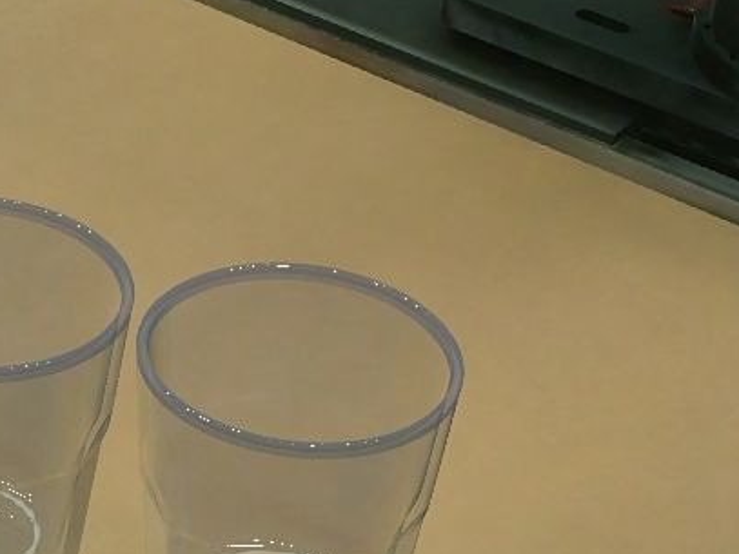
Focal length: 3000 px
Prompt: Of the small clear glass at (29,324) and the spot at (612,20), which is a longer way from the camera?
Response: spot at (612,20)

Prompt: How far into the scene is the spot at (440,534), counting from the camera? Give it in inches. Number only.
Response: 25.7

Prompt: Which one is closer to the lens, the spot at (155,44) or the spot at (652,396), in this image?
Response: spot at (652,396)

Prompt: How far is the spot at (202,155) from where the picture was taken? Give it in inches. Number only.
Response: 30.6

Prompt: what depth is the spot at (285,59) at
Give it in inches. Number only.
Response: 32.6

